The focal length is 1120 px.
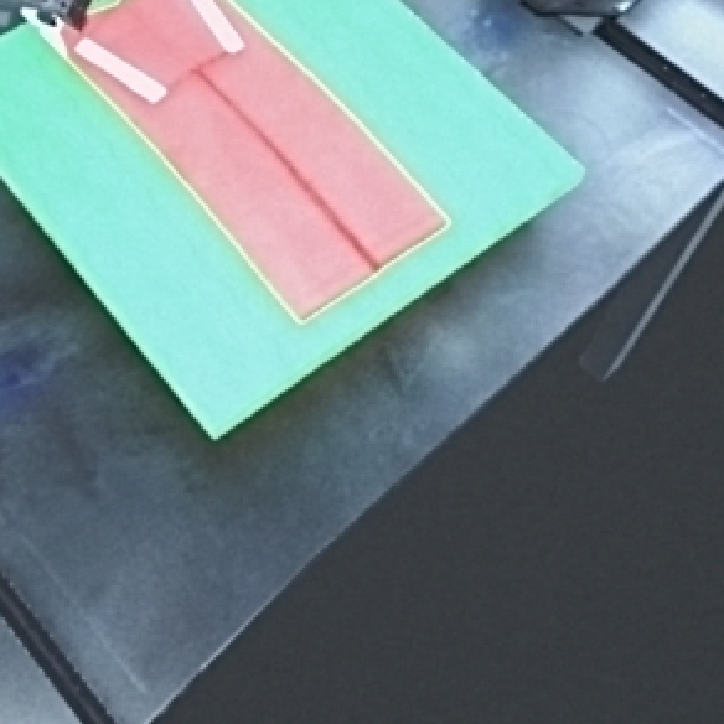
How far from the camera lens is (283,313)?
0.946 metres

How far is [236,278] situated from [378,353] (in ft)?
0.495

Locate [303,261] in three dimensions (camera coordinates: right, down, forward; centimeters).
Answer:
(-5.1, -8.8, 96.1)

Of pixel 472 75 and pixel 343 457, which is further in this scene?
pixel 472 75

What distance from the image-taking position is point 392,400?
3.274 ft

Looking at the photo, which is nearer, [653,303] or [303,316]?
[303,316]

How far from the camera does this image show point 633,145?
1.153m

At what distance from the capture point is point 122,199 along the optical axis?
984 millimetres

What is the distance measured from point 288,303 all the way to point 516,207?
23.5cm

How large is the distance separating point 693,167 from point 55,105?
0.638m

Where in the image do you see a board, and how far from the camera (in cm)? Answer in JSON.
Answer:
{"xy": [234, 335], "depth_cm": 93.2}

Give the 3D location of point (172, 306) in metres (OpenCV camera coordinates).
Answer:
(-0.161, -0.048, 0.940)

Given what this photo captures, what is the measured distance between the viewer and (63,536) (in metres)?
0.916

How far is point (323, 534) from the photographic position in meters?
0.937

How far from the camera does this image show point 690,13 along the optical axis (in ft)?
4.085

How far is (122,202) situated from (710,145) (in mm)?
607

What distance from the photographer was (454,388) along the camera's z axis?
1.009 metres

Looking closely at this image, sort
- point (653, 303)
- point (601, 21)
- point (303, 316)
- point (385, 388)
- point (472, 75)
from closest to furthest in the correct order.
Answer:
point (303, 316) < point (385, 388) < point (472, 75) < point (601, 21) < point (653, 303)
